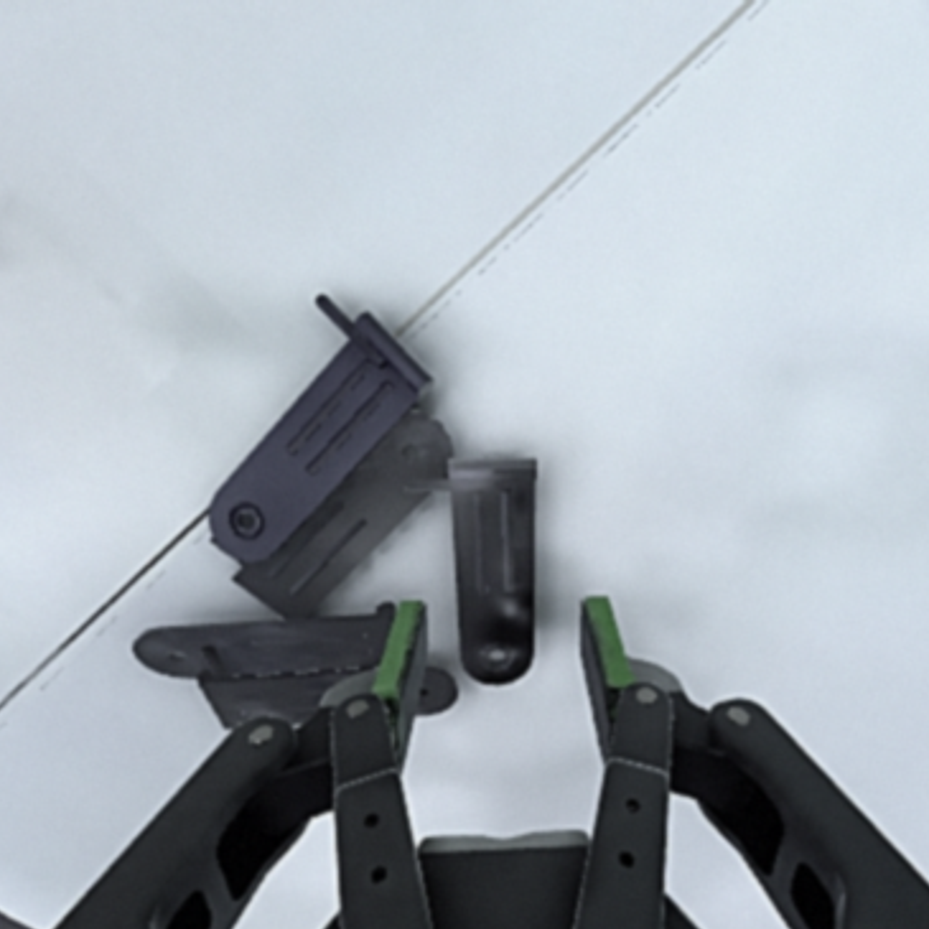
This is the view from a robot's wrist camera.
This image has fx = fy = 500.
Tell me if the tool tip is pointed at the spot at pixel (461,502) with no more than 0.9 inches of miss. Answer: nope
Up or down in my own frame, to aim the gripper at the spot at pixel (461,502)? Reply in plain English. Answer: In the tool frame, pointing straight at the spot at pixel (461,502) requires the gripper to move up.
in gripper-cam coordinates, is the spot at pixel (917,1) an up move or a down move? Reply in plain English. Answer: Looks like up.
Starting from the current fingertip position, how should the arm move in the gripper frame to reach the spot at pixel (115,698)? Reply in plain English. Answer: Approximately 6.3 inches to the left, 2.2 inches down and 1.3 inches forward.
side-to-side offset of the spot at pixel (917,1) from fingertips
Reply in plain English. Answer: From here, 4.9 inches to the right.
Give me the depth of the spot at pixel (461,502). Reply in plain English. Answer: Its depth is about 6.9 inches.
